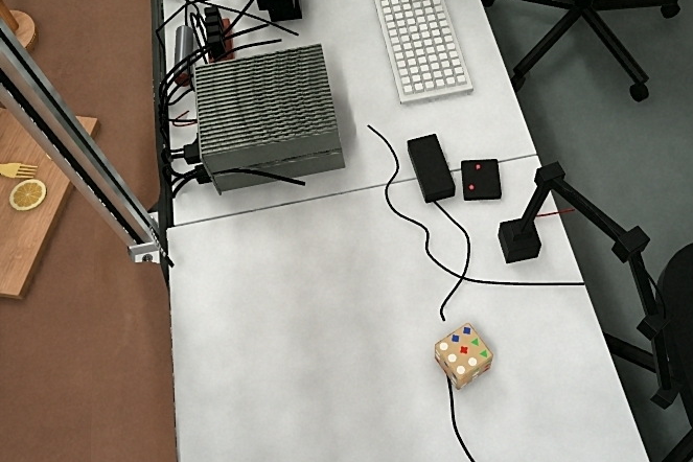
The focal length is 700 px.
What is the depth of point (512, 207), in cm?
110.3
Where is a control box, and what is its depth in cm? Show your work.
Location: (264, 120)
Edge pixels: (232, 59), (256, 184)
Span in pixels = √((256 − 232)² + (184 − 59)²) = 127 px
Real span ≈ 20.5 cm
Distance = focal length × real span ÷ span in pixels = 700 × 20.5 ÷ 127 = 113.0 cm
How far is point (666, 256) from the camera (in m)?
1.844
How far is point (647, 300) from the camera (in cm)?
77.3
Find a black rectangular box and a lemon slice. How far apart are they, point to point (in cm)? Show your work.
Black rectangular box: at (433, 179), depth ≈ 110.2 cm
Lemon slice: at (24, 201), depth ≈ 111.1 cm
Difference across the image ≈ 65.4 cm
Depth difference = 111.1 − 110.2 = 0.9 cm
Distance = √(difference across the image² + depth difference²) = √(65.4² + 0.9²) = 65.4 cm
